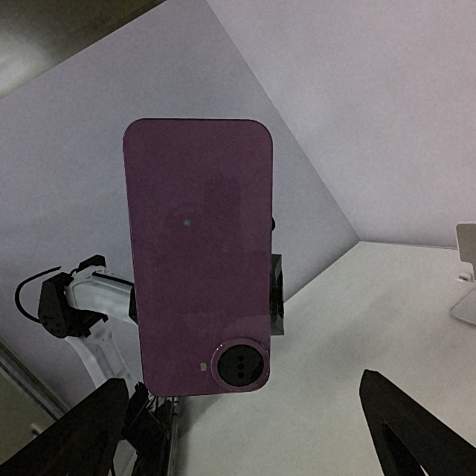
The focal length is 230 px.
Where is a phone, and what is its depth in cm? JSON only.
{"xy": [201, 291], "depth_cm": 11.9}
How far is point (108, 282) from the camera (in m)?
0.352
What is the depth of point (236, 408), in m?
0.489
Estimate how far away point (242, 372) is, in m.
0.125
